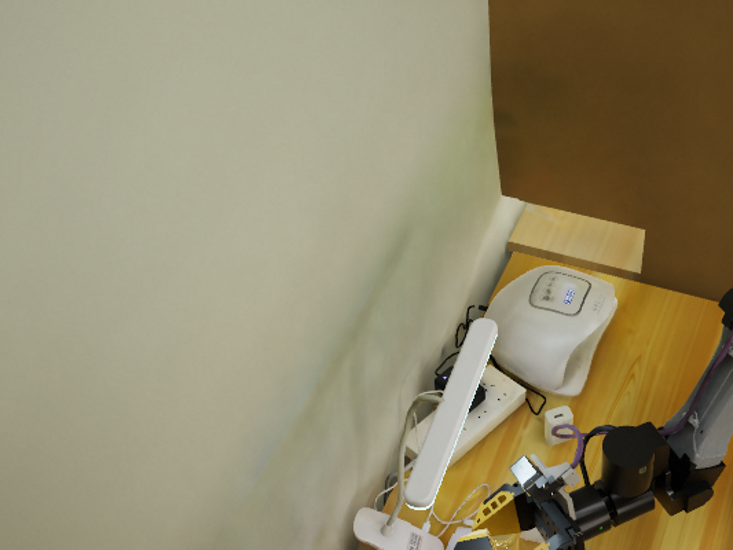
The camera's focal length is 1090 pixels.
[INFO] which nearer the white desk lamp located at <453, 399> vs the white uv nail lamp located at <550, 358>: the white desk lamp
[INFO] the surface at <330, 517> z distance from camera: 4.5 ft
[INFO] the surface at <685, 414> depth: 4.0 ft
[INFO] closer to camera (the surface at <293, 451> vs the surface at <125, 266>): the surface at <125, 266>
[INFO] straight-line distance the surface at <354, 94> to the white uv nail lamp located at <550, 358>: 2.0 ft
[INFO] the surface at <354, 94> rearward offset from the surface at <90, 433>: 1.0 ft
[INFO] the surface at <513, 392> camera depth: 5.2 ft
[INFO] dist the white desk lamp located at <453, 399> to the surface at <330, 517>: 0.9 ft
